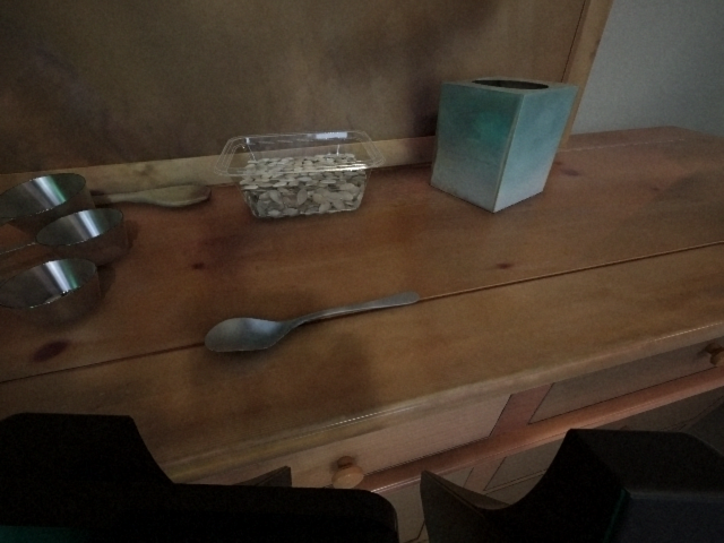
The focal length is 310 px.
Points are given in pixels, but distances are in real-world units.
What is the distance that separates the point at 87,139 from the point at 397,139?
417mm

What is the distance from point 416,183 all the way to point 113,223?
1.256ft

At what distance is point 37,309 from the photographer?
227mm

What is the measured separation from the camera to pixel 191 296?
0.898 ft

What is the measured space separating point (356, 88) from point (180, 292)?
1.166 feet

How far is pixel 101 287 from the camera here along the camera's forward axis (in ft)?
0.932

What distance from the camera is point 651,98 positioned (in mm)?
695

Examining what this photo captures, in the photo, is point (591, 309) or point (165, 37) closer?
point (591, 309)

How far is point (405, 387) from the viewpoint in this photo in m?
0.204

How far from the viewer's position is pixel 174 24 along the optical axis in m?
0.359

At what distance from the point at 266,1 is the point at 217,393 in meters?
0.429

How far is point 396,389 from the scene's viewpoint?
7.99 inches

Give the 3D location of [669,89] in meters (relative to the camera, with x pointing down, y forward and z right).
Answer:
(-0.403, 0.693, 0.681)

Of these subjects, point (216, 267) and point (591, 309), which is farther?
point (216, 267)

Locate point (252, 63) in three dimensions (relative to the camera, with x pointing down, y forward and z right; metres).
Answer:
(-0.263, 0.396, -0.138)

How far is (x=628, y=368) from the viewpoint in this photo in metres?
0.420

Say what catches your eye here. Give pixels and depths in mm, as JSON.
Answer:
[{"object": "silver spoon", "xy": [260, 335], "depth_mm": 237}, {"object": "silver cup", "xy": [35, 281], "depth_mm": 260}, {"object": "wooden spoon", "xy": [192, 197], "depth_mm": 427}, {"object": "teal tissue box", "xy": [501, 169], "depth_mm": 361}, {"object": "clear plastic container", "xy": [268, 179], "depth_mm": 346}]

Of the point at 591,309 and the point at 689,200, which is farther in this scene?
the point at 689,200
